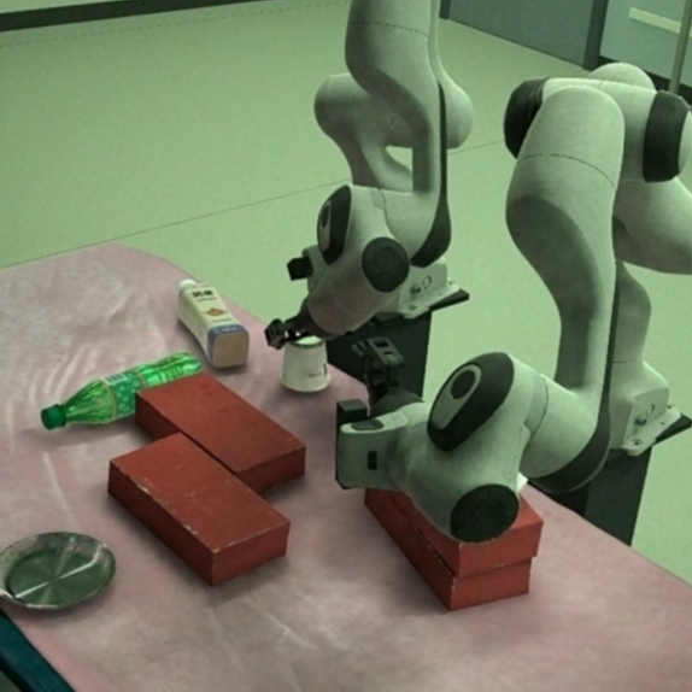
Out of the silver metal plate at pixel (29, 561) and the milk tea bottle at pixel (224, 347), closest to the camera is the silver metal plate.
From the lens, the red brick at pixel (478, 586) is about 1.55 m away.
